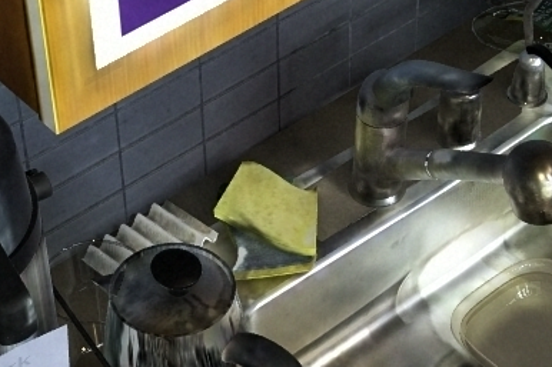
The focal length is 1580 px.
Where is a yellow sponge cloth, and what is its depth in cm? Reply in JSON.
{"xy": [285, 229], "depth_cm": 146.4}
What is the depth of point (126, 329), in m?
1.144
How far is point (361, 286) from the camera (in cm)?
151.5
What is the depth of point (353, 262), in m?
1.490
